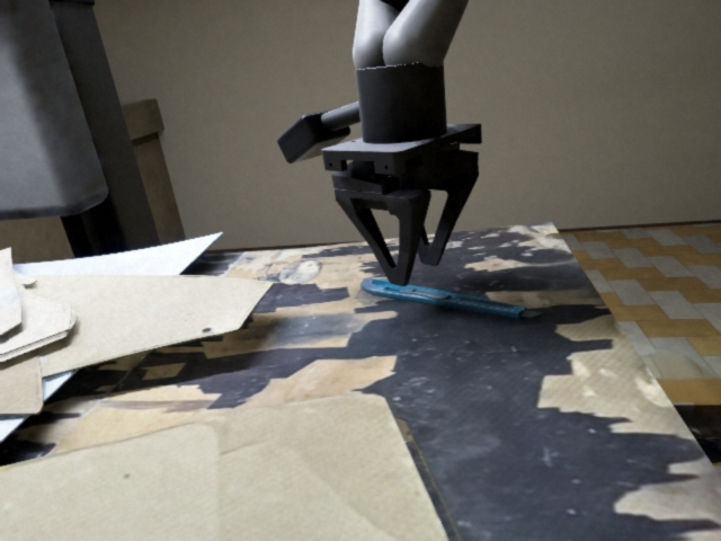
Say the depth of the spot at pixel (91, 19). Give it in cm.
78.4cm.
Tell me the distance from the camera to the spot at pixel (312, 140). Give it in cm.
37.0cm.
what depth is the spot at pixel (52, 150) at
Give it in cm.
65.6cm.
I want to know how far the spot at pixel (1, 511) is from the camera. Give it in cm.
22.3cm.
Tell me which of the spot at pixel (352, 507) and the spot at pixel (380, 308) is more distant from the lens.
The spot at pixel (380, 308).
